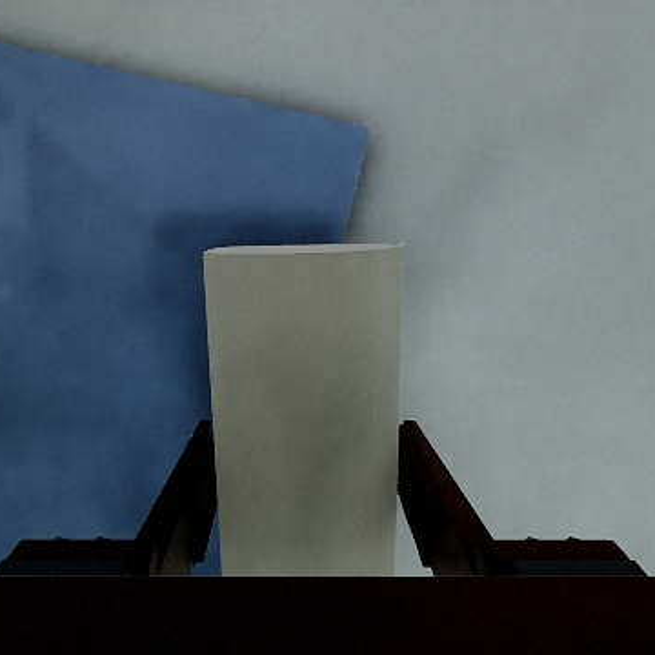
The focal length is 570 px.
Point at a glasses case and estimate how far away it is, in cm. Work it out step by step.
Position in the image: (284, 490)
Edge pixels: (213, 410), (400, 410)
Apparent span = 400 - 213 = 187 px
True span ~ 5.2 cm
Distance from the camera = focal length * true span / apparent span = 570 * 5.2 / 187 = 15.9 cm
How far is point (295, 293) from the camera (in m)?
0.141
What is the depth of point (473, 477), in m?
0.224
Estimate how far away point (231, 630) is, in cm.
8.2
